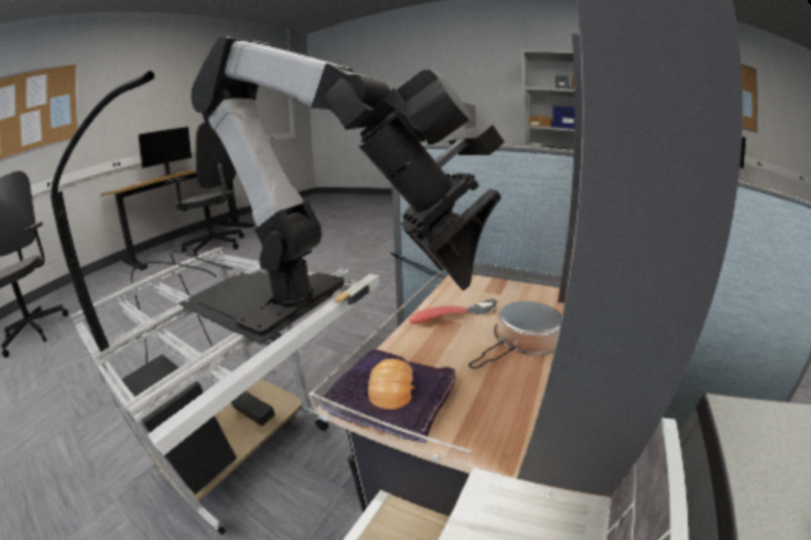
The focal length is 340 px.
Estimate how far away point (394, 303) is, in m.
1.674
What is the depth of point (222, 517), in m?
0.611
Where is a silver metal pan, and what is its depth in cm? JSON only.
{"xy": [531, 324], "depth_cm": 39.7}
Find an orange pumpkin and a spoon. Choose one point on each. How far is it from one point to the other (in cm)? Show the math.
Orange pumpkin: at (387, 374), depth ≈ 31.3 cm
Spoon: at (429, 314), depth ≈ 46.2 cm
Difference in the image plane ≈ 6.7 cm
Depth difference = 46.2 − 31.3 = 14.9 cm
Total distance = √(difference in the image plane² + depth difference²) = √(6.7² + 14.9²) = 16.3 cm
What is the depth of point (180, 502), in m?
0.622
